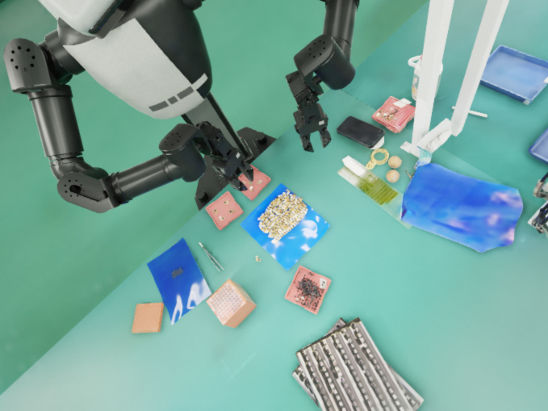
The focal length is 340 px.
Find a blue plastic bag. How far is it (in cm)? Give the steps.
Pixel: (462, 199)
Edges: (451, 239), (471, 177)
Size in the image = √((471 − 451)² + (239 − 177)²) = 65 px
Physical size ≈ 19.0 cm
Distance = focal length × physical size ÷ size in the image = 340 × 19.0 ÷ 65 = 99.4 cm
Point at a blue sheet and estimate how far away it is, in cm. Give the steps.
Pixel: (181, 273)
Edges: (159, 290), (200, 270)
Size in the image = √((200 − 159)² + (290 − 270)²) = 46 px
Physical size ≈ 14.7 cm
Distance = focal length × physical size ÷ size in the image = 340 × 14.7 ÷ 46 = 108.7 cm
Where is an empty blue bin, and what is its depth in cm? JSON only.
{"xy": [512, 80], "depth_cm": 108.2}
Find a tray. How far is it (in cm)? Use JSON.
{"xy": [407, 111], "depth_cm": 110.0}
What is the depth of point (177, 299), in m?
1.02
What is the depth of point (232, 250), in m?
1.06
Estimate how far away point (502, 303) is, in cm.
81.4
